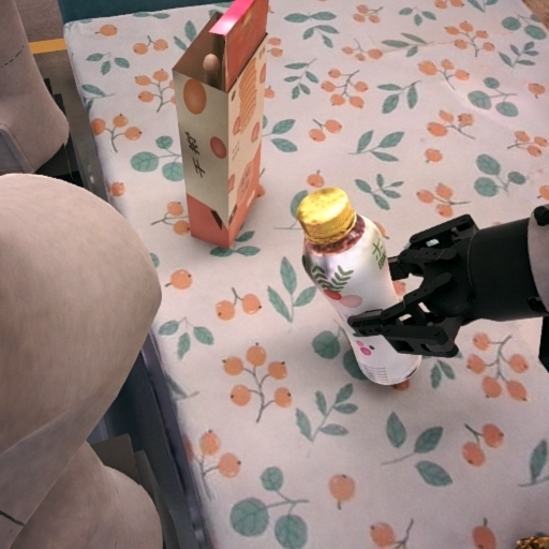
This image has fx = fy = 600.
distance camera the surface at [305, 413]
Use a full sentence. The range from the camera to the surface at [305, 413] is 0.601 m.
Estimate how far from the lens the wooden stick seen at [212, 76] is. Use a full sentence. The wooden stick seen at [212, 76] lies at roughly 0.512 m from the camera.
Along the viewing direction, how far away is the surface at [256, 57]? Use a full sentence. The camera is separated from the surface at [256, 57] by 0.533 m.
The surface at [419, 399] or the white bottle seen at [367, 284]: which one is farther away from the camera? Use a full sentence. Between the surface at [419, 399] and the white bottle seen at [367, 284], the greater distance from the camera belongs to the surface at [419, 399].
Measure the biscuit box seen at [210, 110] to the wooden stick seen at [212, 76], straight line. Use a full sentence. The Euclidean distance from the biscuit box seen at [210, 110] to the wooden stick seen at [212, 76] measures 0.029 m.
The white bottle seen at [367, 284] and the surface at [256, 57]: distance? Use a full sentence. The straight-line distance between the white bottle seen at [367, 284] and the surface at [256, 57] is 0.226 m.
